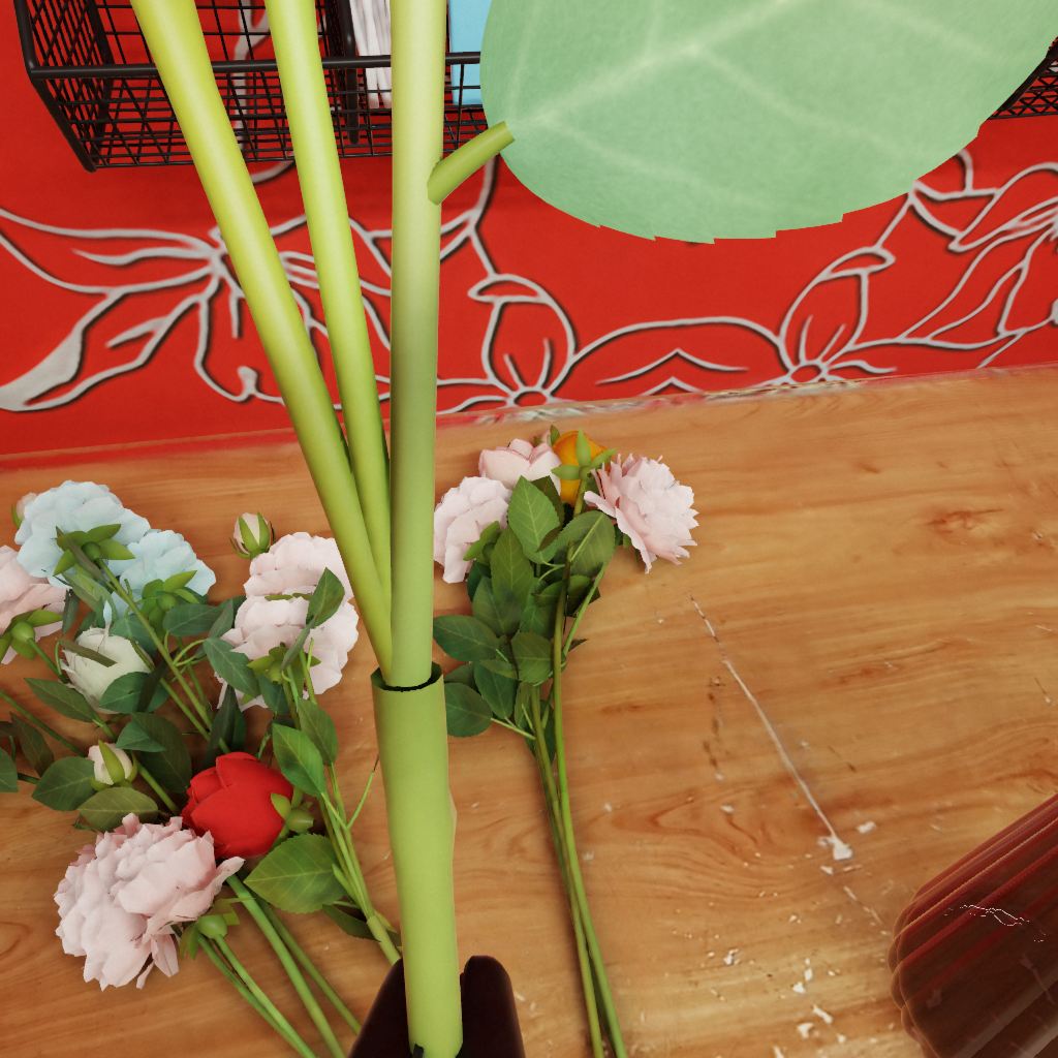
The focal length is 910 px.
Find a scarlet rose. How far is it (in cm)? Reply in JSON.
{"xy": [248, 794], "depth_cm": 43.8}
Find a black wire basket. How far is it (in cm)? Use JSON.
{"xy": [29, 22], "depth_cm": 33.9}
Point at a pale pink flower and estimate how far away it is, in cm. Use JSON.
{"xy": [157, 868], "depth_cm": 38.8}
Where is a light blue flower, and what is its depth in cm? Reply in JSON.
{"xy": [136, 565], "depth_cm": 52.1}
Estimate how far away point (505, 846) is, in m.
0.467
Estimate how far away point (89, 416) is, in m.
0.659
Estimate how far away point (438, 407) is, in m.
0.710
